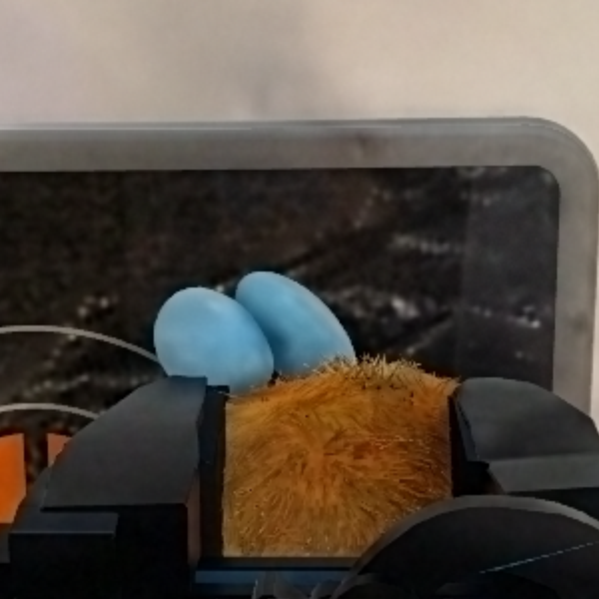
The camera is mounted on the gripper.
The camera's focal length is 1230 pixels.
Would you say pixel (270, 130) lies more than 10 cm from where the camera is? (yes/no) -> yes
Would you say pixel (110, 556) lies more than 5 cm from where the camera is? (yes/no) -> yes
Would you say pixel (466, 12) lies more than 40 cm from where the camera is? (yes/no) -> no
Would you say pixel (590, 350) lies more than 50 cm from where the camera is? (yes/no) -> no
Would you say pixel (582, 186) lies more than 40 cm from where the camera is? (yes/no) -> no
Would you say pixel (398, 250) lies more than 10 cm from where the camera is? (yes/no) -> yes
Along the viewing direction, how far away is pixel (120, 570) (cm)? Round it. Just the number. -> 12
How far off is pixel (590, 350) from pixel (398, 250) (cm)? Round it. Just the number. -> 4
